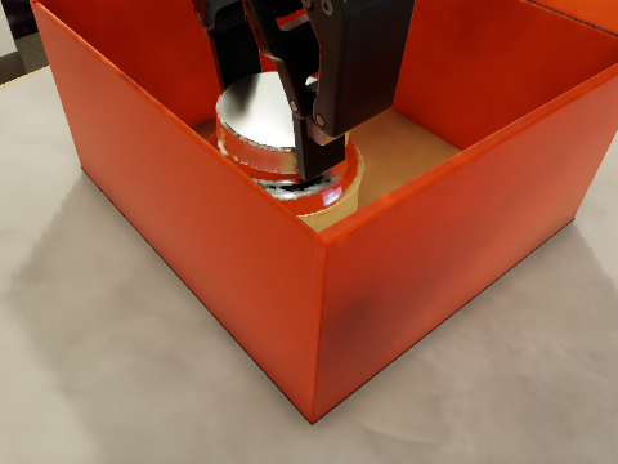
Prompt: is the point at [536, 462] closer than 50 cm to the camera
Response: Yep.

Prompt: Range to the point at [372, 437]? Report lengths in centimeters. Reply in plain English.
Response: It's about 22.6 cm away.

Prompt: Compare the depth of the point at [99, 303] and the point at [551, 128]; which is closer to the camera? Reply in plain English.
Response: Looks like the point at [551, 128].

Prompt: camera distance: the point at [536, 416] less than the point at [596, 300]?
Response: Yep.

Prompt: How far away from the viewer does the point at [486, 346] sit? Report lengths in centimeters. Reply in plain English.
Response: It's roughly 25.9 cm from the lens.

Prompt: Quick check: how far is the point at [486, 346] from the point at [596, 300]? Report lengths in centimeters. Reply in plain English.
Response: About 6.7 cm, straight-line.

